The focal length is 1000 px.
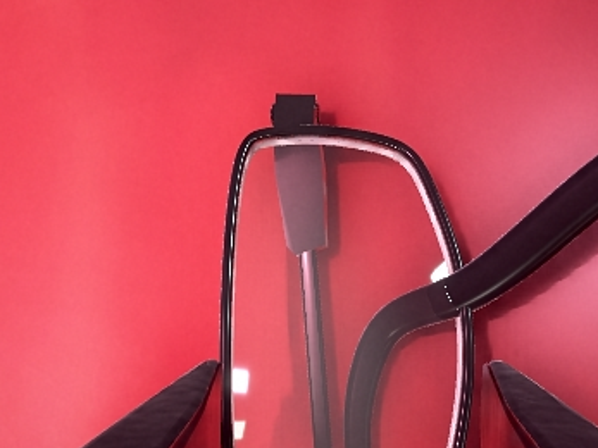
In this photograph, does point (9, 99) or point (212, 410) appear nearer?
point (212, 410)

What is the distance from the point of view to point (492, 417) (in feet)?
0.335

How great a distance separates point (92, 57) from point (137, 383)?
48 mm

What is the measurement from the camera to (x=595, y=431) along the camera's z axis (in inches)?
3.46

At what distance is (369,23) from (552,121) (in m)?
0.028

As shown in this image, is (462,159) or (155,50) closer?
(462,159)

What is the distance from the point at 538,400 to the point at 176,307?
5.5 cm

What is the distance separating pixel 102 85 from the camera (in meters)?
0.145

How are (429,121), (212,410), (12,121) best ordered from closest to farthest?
(212,410)
(429,121)
(12,121)

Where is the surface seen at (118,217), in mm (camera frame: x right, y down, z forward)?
(-25, -1, 140)

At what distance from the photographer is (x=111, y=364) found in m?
0.137

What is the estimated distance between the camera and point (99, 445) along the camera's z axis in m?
0.087

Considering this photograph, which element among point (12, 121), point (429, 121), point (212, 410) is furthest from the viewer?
point (12, 121)

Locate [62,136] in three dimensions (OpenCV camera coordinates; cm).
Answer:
(-3.4, -1.3, 14.6)

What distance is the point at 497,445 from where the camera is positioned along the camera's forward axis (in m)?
0.098

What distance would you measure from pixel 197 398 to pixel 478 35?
0.057 m

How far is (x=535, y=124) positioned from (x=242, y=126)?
39mm

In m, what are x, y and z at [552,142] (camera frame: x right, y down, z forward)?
(0.030, -0.010, 0.117)

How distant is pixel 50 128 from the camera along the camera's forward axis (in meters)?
0.148

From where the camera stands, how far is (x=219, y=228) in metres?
0.133

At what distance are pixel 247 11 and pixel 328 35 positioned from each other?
1.3 cm

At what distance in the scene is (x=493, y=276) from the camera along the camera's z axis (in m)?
0.110
